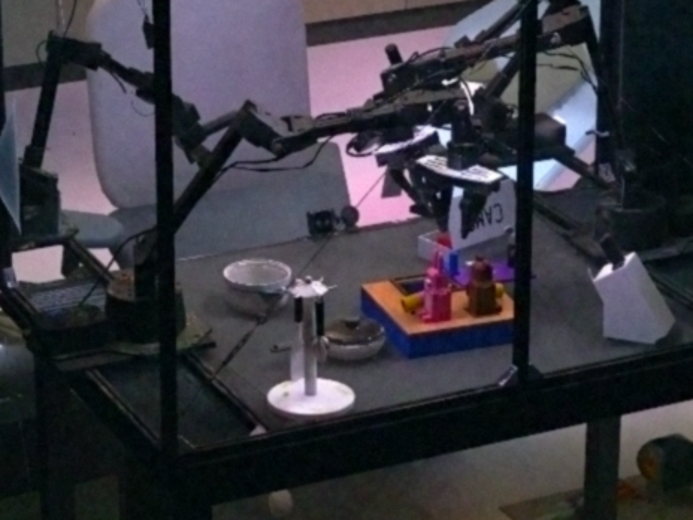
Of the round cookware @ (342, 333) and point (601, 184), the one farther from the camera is point (601, 184).
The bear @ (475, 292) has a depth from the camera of 4.51 m.
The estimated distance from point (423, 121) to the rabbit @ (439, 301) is 0.30 m.
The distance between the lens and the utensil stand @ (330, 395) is 4.31 m.
